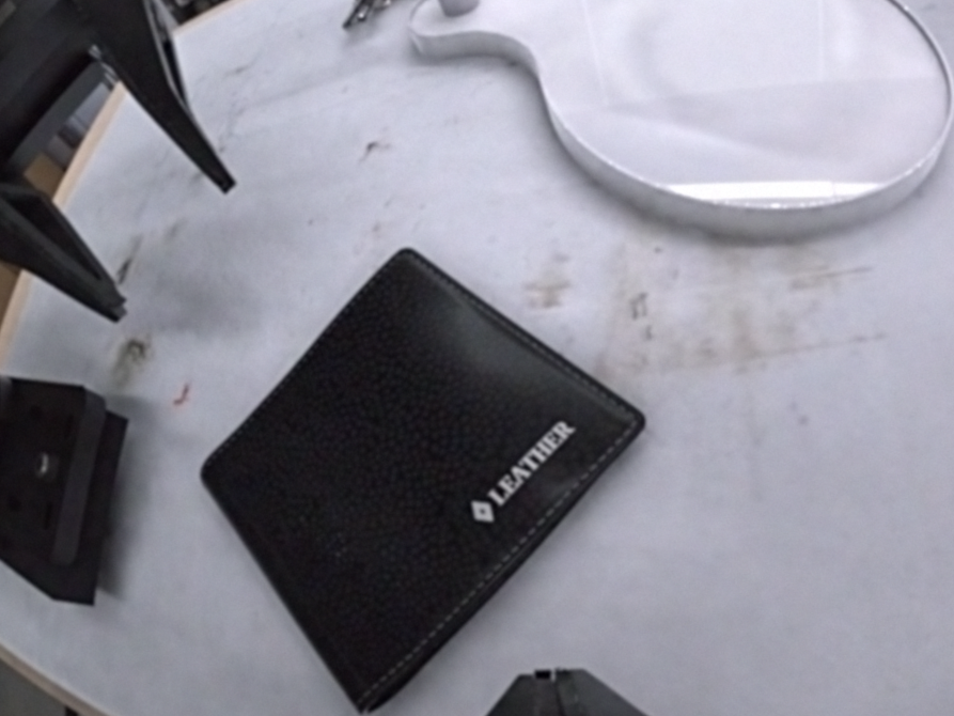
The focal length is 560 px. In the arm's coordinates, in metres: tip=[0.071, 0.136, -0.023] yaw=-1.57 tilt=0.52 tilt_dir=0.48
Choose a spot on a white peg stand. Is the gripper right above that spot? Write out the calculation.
White peg stand: pixel (763, 52)
Going straight down, the gripper lands at: (603, 653)
Offset right in the picture ≈ 0.077 m
Offset up in the picture ≈ 0.197 m
Picture right, in the arm's axes = (cos(yaw), sin(yaw)) = (cos(-1.57), sin(-1.57)) = (0.001, -1.000)
Picture up, in the arm's axes = (-sin(yaw), cos(yaw)) = (1.000, 0.001)
Move = offset right × picture right + offset up × picture up = 0.077 × (0.001, -1.000) + 0.197 × (1.000, 0.001) = (0.197, -0.077) m
New position = tip + move = (0.071, 0.136) + (0.197, -0.077) = (0.268, 0.059) m
Distance to move = √(0.197² + (-0.077)²) = 0.212 m
Lined up (within 0.02 m)? 0.212 ≥ 0.02, so no
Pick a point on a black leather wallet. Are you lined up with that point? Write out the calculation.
Black leather wallet: pixel (381, 480)
Going straight down, the gripper lands at: (603, 653)
Offset right in the picture ≈ -0.058 m
Offset up in the picture ≈ 0.047 m
Picture right, in the arm's axes = (cos(yaw), sin(yaw)) = (cos(-1.57), sin(-1.57)) = (0.001, -1.000)
Picture up, in the arm's axes = (-sin(yaw), cos(yaw)) = (1.000, 0.001)
Move = offset right × picture right + offset up × picture up = -0.058 × (0.001, -1.000) + 0.047 × (1.000, 0.001) = (0.047, 0.058) m
New position = tip + move = (0.071, 0.136) + (0.047, 0.058) = (0.118, 0.194) m
Distance to move = √(0.047² + 0.058²) = 0.075 m
Lined up (within 0.02 m)? 0.075 ≥ 0.02, so no
